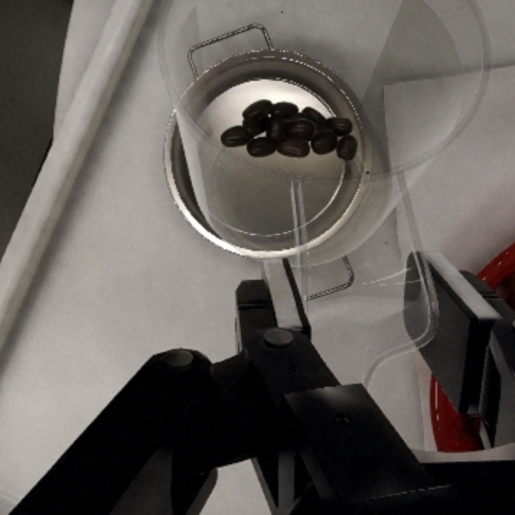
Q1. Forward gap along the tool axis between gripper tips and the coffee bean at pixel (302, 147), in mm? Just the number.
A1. 85

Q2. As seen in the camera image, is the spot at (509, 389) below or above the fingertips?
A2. below

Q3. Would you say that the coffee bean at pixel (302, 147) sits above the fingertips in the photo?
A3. yes

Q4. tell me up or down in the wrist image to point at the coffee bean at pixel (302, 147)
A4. up

